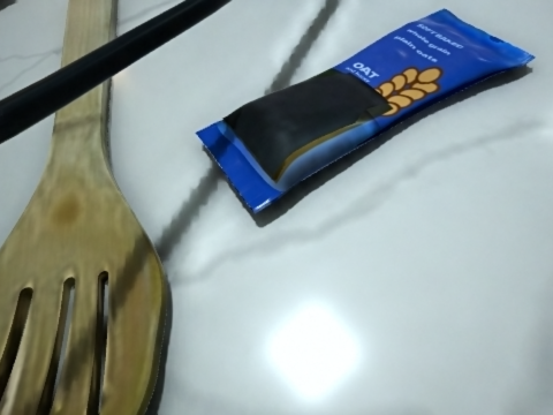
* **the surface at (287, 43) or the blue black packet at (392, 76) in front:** blue black packet at (392, 76)
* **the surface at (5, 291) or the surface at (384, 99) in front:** surface at (5, 291)
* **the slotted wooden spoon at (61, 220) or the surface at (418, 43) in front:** slotted wooden spoon at (61, 220)
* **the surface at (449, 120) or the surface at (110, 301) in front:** surface at (110, 301)
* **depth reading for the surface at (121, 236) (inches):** 5.4
